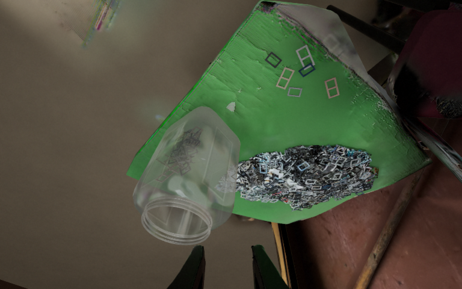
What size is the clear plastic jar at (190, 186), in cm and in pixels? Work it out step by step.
Real size ~ 18.7 cm
Edges: (162, 240), (225, 123)
Apparent size = sqrt((225 - 162)**2 + (240 - 123)**2) = 133 px
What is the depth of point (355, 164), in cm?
43.2
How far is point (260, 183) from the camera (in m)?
0.47
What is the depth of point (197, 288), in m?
0.10
